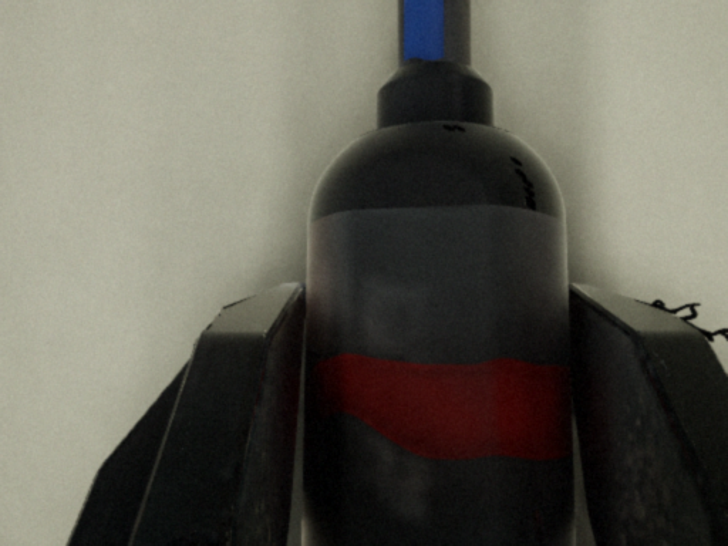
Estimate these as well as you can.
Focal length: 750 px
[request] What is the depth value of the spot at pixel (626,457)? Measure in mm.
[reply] Around 78 mm.
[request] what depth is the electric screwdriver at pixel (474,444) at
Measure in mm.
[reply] Maybe 81 mm.
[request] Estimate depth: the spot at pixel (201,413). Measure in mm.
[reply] 67 mm.
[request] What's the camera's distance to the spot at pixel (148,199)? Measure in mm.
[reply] The spot at pixel (148,199) sits about 129 mm away.
